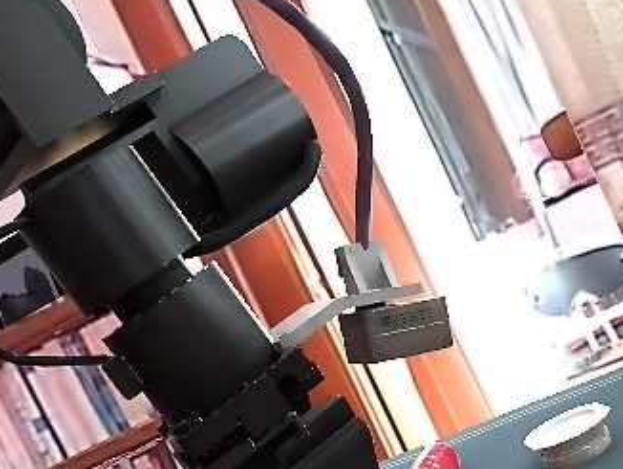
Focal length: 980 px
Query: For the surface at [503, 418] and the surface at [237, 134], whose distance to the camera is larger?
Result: the surface at [503, 418]
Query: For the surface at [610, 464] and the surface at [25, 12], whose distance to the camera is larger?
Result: the surface at [610, 464]
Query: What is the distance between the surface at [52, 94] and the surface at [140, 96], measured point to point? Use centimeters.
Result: approximately 4.2 cm
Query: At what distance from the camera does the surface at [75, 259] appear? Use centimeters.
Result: approximately 40.0 cm
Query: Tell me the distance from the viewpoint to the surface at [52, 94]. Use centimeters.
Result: approximately 38.7 cm
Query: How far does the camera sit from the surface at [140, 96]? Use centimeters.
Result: approximately 41.9 cm
